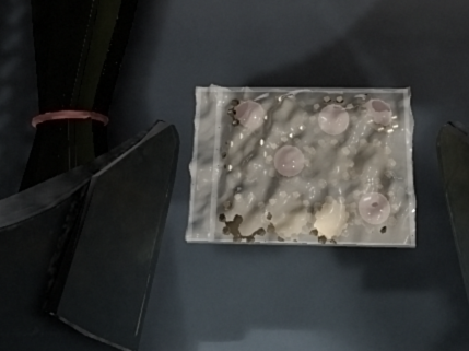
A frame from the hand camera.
[INFO] the clear packet @ 320,189 aperture needed: 81 mm.
[INFO] the clear packet @ 320,189 z distance from camera: 157 mm.
